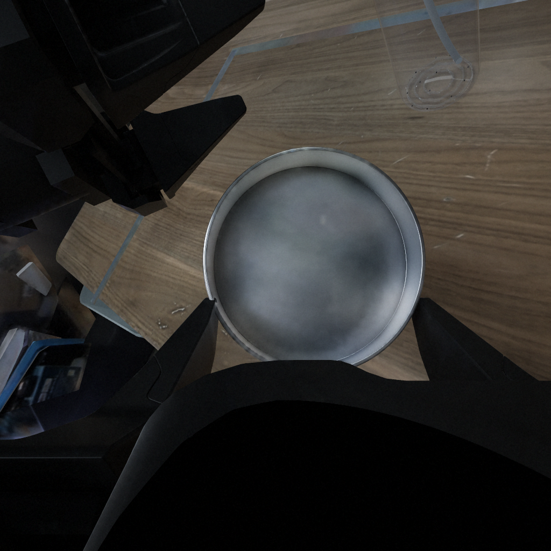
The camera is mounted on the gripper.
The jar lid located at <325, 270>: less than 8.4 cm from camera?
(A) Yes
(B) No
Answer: B
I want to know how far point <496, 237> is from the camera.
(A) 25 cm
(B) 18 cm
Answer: A
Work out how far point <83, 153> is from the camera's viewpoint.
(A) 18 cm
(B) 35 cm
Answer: A
